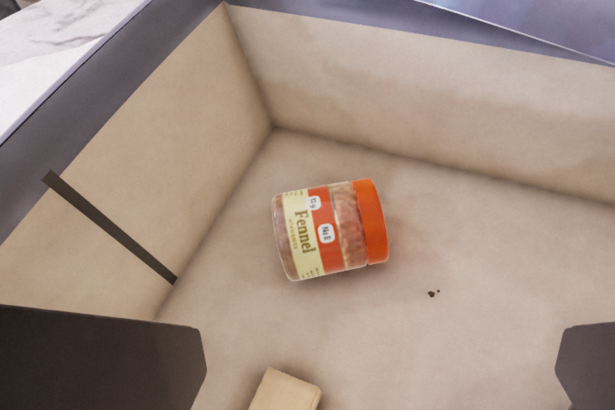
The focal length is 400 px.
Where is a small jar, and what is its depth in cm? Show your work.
Location: (314, 240)
Opposite edges: (310, 187), (328, 274)
Span in pixels = √((328 - 310)² + (274 - 187)²) = 89 px
Physical span ≈ 4.4 cm
Distance from the camera = focal length · physical span / span in pixels = 400 · 4.4 / 89 = 19.8 cm
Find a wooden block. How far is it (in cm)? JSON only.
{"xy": [278, 409], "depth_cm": 17.1}
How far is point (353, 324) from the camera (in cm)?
20.5
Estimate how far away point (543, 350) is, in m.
0.194
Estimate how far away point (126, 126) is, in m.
0.169
